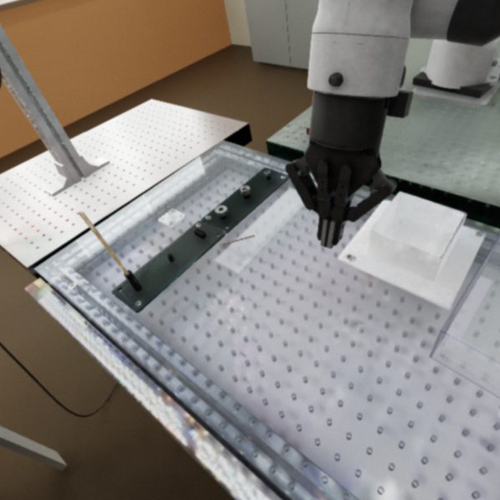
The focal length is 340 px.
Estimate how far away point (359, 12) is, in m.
0.27
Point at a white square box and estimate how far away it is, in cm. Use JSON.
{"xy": [437, 262], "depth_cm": 47.2}
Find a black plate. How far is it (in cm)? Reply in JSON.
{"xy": [160, 278], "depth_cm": 56.0}
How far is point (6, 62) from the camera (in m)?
0.62
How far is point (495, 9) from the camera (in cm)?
29.7
